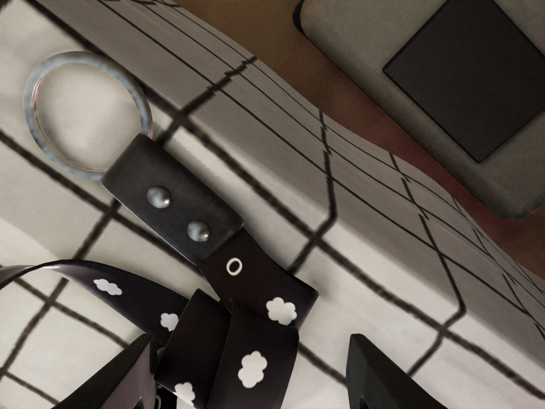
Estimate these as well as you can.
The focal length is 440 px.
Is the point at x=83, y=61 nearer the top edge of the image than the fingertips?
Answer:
Yes.
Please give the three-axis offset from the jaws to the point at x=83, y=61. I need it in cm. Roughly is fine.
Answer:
Looks like 4 cm to the left, 7 cm up and 2 cm forward.
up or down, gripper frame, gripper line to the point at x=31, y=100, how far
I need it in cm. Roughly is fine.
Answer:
Move 6 cm up.
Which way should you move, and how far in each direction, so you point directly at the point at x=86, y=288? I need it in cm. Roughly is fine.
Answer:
It needs 5 cm to the left and 1 cm up.
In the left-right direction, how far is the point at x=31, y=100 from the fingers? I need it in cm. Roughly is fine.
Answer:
Close to 5 cm to the left.
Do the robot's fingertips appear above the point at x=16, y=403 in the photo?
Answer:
Yes.
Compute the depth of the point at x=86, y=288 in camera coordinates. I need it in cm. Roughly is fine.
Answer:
Maybe 12 cm.
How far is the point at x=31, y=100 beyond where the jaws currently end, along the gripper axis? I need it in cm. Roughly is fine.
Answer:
Looks like 2 cm.
